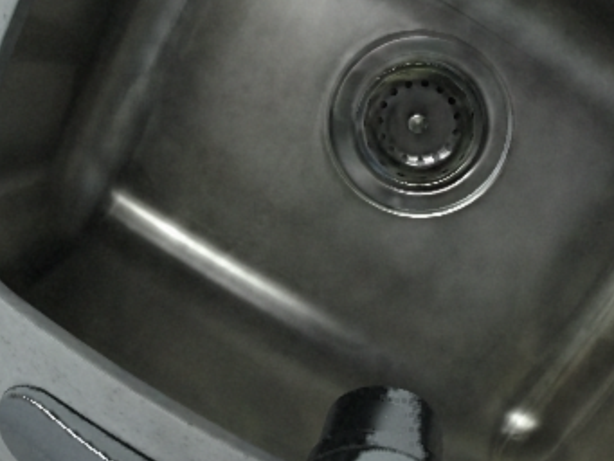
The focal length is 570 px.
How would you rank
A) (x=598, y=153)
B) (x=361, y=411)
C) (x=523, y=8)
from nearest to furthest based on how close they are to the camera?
1. (x=361, y=411)
2. (x=523, y=8)
3. (x=598, y=153)

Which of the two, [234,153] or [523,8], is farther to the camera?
[234,153]

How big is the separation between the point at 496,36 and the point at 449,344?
211mm

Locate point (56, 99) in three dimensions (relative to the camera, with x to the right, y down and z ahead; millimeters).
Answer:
(-152, -75, 313)

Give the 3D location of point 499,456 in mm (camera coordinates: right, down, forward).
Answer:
(133, 165, 368)

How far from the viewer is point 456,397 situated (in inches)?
15.24

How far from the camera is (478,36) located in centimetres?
32.3

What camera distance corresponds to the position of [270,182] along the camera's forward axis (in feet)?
1.219

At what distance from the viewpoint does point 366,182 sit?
363 mm

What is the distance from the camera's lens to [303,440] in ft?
0.986

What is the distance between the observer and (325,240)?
1.234 feet

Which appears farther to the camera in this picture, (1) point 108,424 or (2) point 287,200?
(2) point 287,200

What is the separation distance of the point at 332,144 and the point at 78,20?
0.572 feet

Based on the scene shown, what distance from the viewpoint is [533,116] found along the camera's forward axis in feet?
1.085

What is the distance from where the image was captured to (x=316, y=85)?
0.349 m

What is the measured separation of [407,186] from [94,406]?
9.11 inches

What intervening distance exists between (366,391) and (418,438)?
0.042 feet
